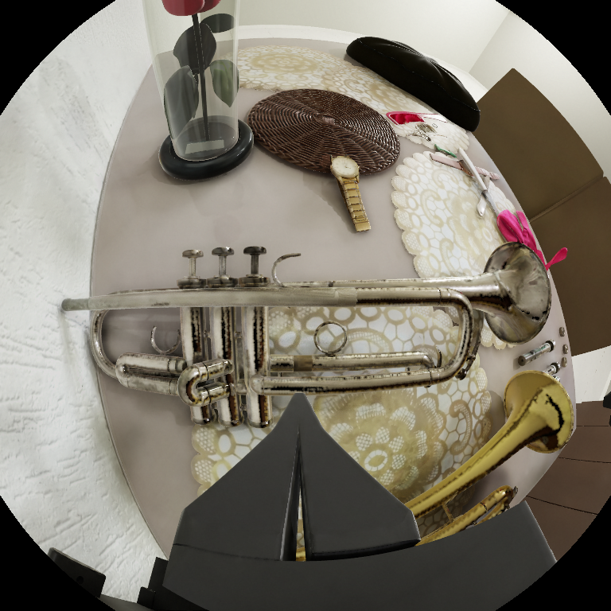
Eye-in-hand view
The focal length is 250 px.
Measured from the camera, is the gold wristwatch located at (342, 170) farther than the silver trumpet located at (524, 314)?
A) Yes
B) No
A
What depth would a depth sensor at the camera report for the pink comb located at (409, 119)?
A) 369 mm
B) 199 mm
A
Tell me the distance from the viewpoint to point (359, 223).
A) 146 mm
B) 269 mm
B
